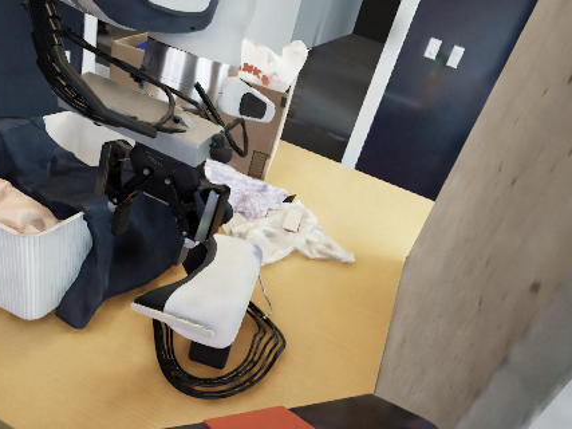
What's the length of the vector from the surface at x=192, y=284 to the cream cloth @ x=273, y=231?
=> 423 millimetres
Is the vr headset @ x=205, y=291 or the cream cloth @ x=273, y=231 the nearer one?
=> the vr headset
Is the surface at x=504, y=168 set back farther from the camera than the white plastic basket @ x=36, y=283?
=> no
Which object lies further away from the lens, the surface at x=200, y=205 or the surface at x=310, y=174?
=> the surface at x=310, y=174
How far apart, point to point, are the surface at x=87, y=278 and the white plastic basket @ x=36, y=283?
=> 67 millimetres
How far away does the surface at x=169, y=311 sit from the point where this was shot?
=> 547 millimetres
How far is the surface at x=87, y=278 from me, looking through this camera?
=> 622 millimetres
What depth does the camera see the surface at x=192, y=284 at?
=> 552 millimetres
